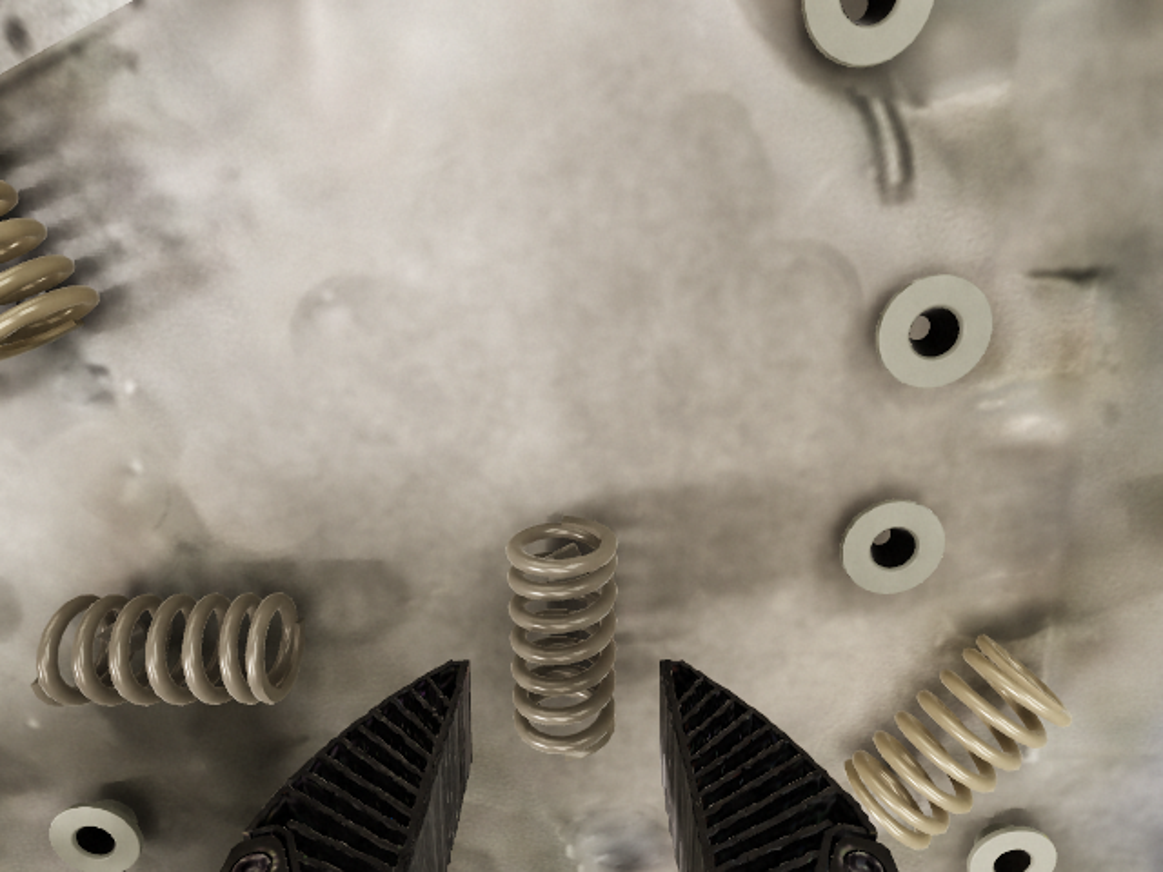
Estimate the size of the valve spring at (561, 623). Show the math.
Actual size ≈ 5.4 cm
Edge pixels: (561, 523), (561, 753)
Size in pixels = 753 - 523 = 230 px
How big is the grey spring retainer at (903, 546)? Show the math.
Actual size ≈ 2.6 cm
Edge pixels: (839, 546), (944, 546)
Size in pixels = 944 - 839 = 105 px
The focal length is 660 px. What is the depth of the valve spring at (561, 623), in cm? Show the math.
Depth = focal length * actual size / size in pixels = 660 * 5.4 / 230 = 15.5 cm
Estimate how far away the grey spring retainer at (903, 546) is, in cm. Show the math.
Depth = focal length * actual size / size in pixels = 660 * 2.6 / 105 = 16.3 cm
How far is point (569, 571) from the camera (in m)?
0.143
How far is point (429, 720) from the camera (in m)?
0.122
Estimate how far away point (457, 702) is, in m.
0.123
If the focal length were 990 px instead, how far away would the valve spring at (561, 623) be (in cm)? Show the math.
Depth = focal length * actual size / size in pixels = 990 * 5.4 / 230 = 23.2 cm
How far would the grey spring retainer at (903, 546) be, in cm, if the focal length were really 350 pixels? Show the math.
Depth = focal length * actual size / size in pixels = 350 * 2.6 / 105 = 8.7 cm
